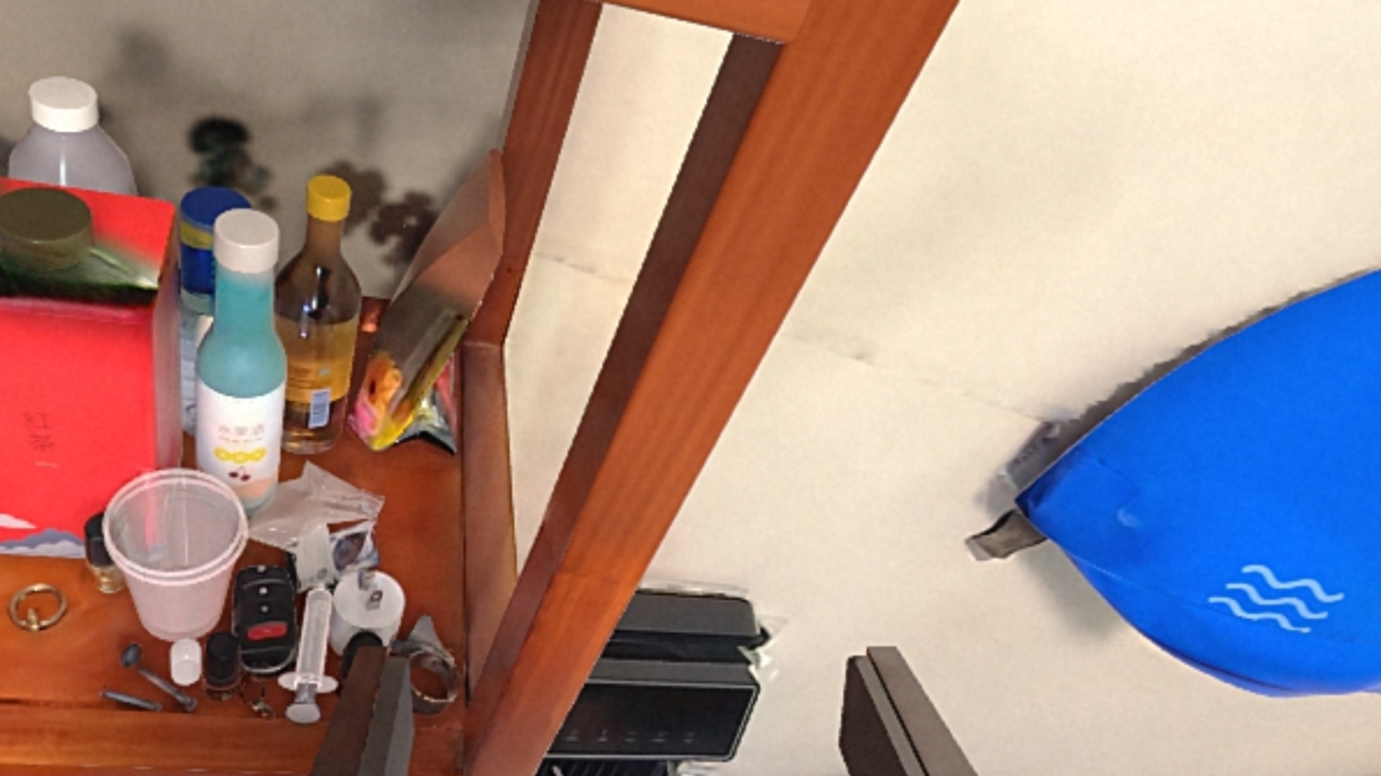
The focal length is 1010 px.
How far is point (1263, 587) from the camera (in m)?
0.833
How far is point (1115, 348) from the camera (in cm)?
81.5
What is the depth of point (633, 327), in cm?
29.8
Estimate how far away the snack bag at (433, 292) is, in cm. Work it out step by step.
True size ≈ 15.5 cm
Edges: (398, 446), (458, 190)
Size in the image = √((458 - 398)² + (446 - 190)²) = 263 px
Depth = focal length × true size / size in the image = 1010 × 15.5 / 263 = 59.5 cm
